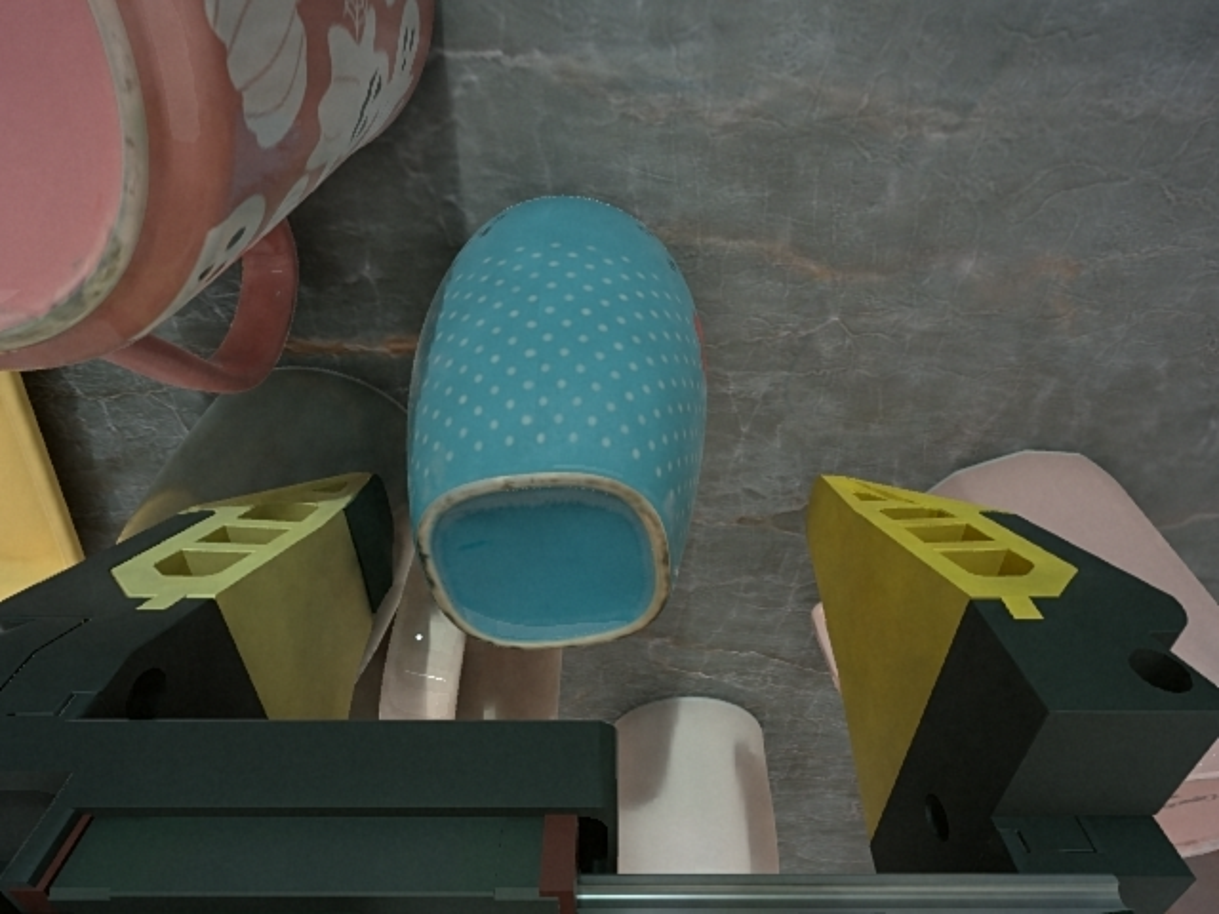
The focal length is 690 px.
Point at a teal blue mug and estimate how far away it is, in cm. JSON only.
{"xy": [587, 518], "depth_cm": 12.8}
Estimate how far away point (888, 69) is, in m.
0.172
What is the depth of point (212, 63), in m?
0.072
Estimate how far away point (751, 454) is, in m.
0.246
